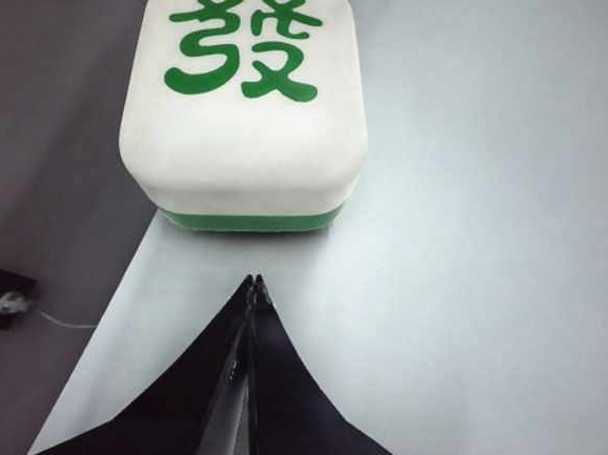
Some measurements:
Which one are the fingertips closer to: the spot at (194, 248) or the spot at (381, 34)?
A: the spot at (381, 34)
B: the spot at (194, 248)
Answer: B
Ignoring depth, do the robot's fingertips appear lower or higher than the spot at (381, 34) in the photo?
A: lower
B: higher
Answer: A
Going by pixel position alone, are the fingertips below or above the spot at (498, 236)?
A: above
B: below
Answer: B
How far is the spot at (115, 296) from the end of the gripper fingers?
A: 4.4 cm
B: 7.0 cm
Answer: B
